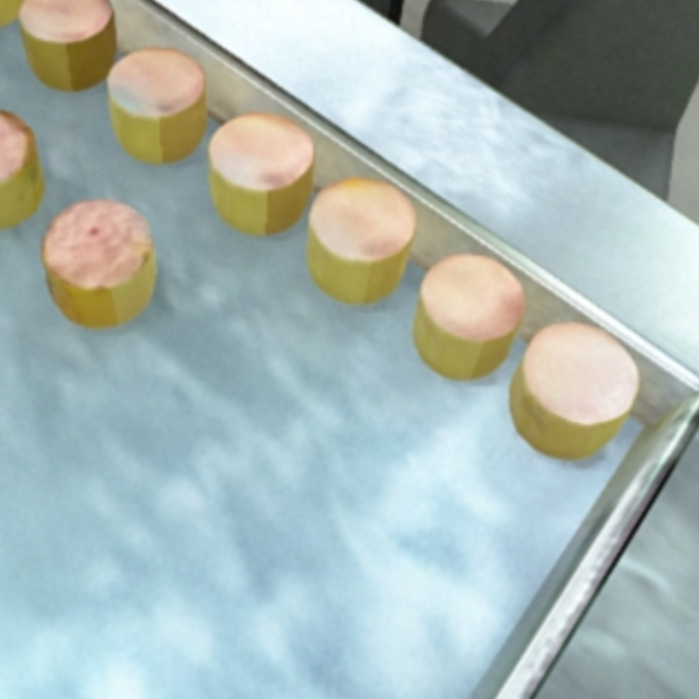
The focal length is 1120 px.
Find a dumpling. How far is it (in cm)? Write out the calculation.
Pixel: (174, 124)
Edges: (157, 48), (157, 163)
Span in the image = 163 − 48 = 115 px
Real span ≈ 4.6 cm
Distance from the camera = focal length × real span / span in the image = 1120 × 4.6 / 115 = 44.8 cm
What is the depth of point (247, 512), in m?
0.365
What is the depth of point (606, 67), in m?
0.895
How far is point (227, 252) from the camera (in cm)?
42.9
